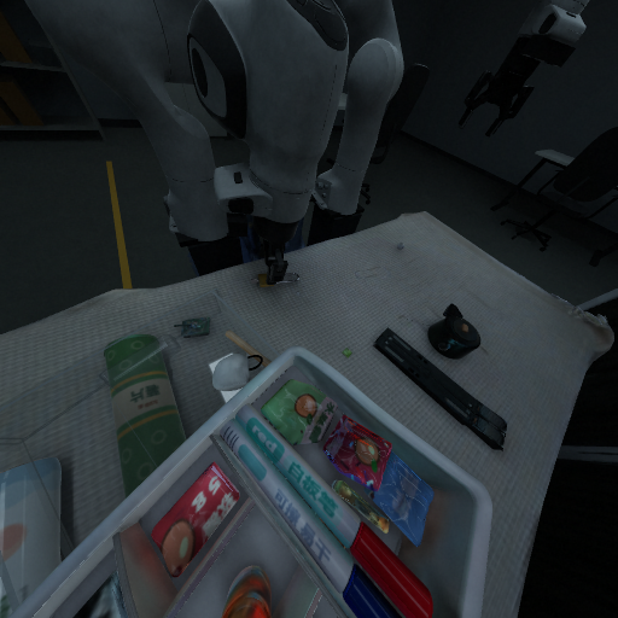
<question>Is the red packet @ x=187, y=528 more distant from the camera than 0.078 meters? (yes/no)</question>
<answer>yes</answer>
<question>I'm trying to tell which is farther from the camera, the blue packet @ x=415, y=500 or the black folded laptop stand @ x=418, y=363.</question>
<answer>the black folded laptop stand</answer>
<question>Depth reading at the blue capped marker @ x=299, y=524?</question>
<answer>about 0.105 meters</answer>
